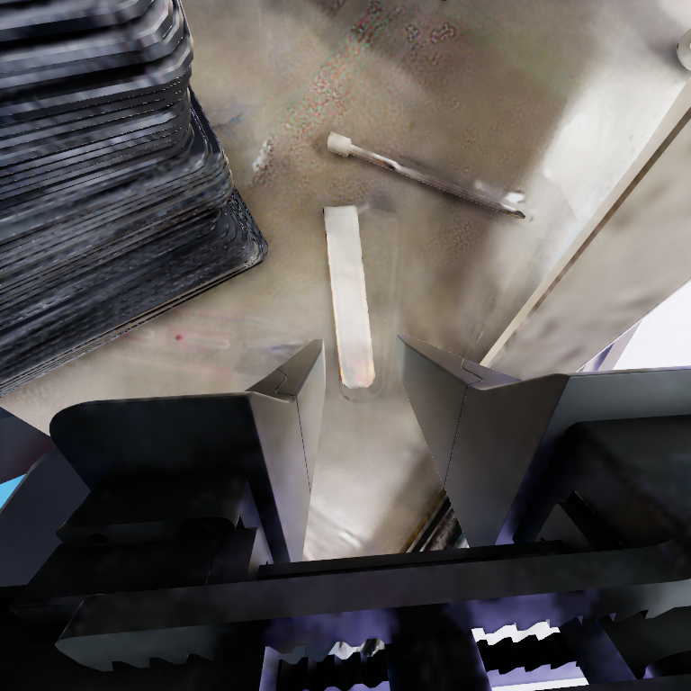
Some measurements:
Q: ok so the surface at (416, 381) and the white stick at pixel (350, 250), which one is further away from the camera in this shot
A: The white stick at pixel (350, 250)
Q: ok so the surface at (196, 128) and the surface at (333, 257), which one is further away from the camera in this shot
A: The surface at (333, 257)
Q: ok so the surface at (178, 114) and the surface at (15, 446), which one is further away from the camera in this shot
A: The surface at (15, 446)
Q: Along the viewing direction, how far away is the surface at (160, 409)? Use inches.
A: 1.4 inches
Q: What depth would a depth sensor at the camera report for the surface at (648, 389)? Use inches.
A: 1.5 inches
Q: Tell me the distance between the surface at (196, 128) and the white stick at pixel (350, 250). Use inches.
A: 3.0 inches
